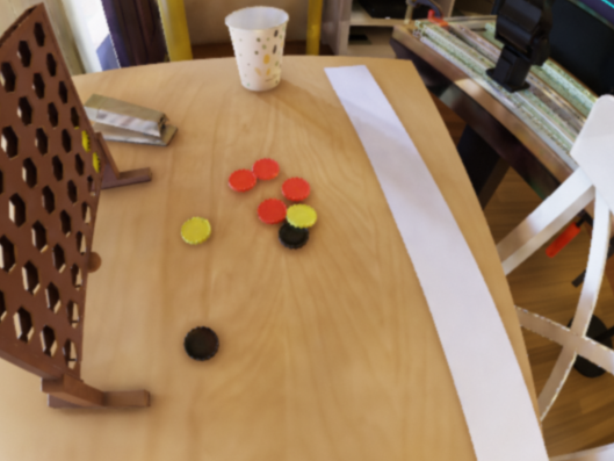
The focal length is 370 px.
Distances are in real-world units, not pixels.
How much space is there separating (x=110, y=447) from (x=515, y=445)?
36.3cm

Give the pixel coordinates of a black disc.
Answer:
(208, 346)

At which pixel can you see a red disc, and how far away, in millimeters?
[289,189], 413 millimeters

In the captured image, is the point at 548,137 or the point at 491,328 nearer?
the point at 491,328

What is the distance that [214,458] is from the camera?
256mm

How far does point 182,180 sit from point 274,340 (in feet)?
0.732

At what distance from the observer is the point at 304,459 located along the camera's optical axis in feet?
0.857

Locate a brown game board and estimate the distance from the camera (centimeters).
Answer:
(38, 196), 22.0 centimeters

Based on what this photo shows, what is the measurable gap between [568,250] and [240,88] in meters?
1.464

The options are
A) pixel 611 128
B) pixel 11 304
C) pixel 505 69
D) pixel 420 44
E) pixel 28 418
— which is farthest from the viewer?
pixel 420 44

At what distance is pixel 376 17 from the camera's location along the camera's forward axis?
1669 mm

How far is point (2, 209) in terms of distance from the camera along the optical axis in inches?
6.80

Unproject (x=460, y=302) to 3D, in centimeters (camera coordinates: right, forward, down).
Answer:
(15.5, 34.5, 7.3)

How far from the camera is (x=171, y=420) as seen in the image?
0.888 ft

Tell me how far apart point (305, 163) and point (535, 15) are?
0.405 metres

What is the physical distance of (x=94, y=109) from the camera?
0.415 meters

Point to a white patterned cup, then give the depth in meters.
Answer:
(266,47), 0.458 meters

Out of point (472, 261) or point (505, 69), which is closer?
point (472, 261)

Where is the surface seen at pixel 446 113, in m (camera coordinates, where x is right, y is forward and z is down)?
(0.720, 1.733, -0.595)

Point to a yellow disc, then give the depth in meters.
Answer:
[195,231], 0.375 meters

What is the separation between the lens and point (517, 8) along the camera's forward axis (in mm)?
416

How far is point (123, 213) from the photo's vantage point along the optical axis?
1.278 ft

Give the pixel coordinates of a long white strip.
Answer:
(448, 268)
